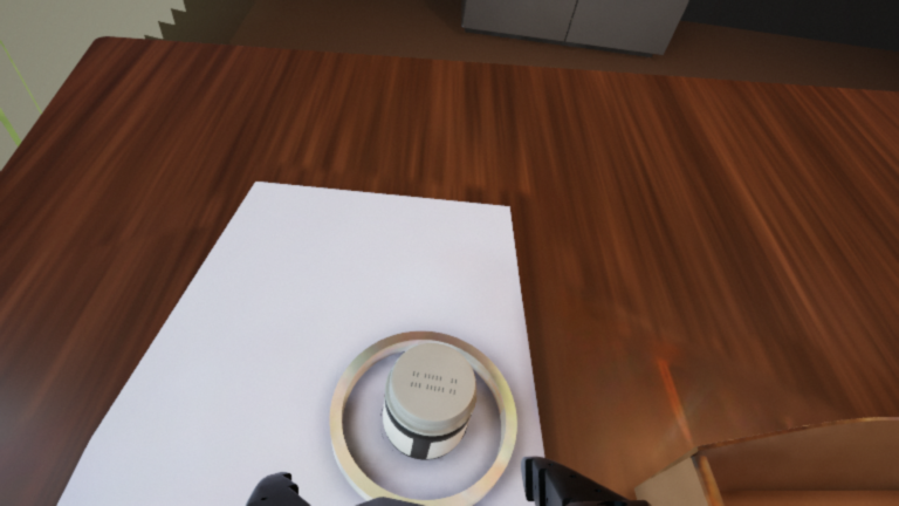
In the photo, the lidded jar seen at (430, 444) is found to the left of the gripper.
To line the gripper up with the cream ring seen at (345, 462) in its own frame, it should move 5.4 centimetres to the left and 2.8 centimetres down.
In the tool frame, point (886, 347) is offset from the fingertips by 28.0 centimetres to the right, 0.6 centimetres up and 18.0 centimetres forward.
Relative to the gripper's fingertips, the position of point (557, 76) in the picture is higher.
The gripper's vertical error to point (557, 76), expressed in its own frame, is 25.1 centimetres up.
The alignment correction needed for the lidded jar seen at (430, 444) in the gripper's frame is 1.6 centimetres to the left and 1.9 centimetres down.
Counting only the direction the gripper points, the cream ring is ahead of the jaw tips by 7.7 centimetres.
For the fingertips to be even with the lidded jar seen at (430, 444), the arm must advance 7.3 centimetres.
